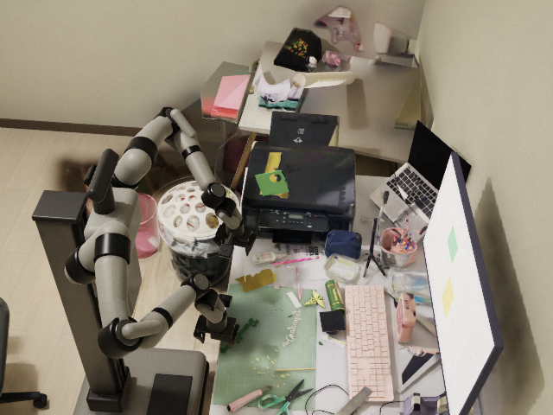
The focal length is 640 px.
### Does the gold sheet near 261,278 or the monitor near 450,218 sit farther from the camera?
gold sheet

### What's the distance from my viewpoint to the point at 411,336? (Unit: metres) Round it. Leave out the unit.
2.1

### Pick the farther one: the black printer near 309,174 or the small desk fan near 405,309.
black printer

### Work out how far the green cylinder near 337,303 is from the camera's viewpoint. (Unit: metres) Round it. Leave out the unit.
2.1

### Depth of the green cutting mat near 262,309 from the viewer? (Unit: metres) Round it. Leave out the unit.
2.1

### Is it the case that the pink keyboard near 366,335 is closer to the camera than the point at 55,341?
Yes.

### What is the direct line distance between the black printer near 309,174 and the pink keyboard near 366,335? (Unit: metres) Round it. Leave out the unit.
0.6

